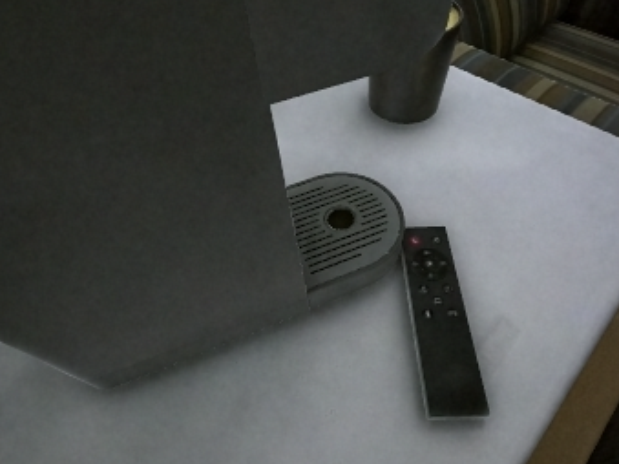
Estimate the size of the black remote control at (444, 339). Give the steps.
Real span ≈ 15.0 cm
Opposite edges: (426, 226), (458, 419)
Span in pixels = √((458 − 426)² + (419 − 226)²) = 196 px
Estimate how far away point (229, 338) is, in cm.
28.8
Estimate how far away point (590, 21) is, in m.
0.98
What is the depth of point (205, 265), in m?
0.21
